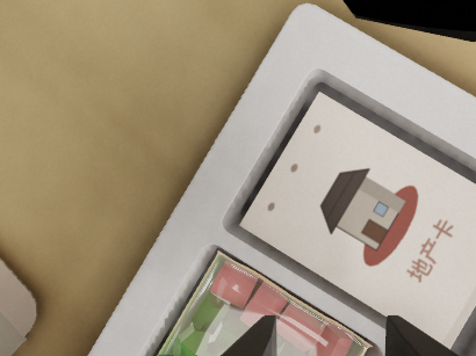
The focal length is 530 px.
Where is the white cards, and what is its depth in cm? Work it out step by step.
Location: (332, 223)
Endpoints: (342, 289), (424, 153)
Apparent span = √((424 - 342)² + (289 - 153)²) = 159 px
Actual span ≈ 4.2 cm
Distance = focal length · actual span / apparent span = 530 · 4.2 / 159 = 14.0 cm
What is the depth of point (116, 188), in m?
0.160
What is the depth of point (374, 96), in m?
0.140
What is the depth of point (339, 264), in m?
0.140
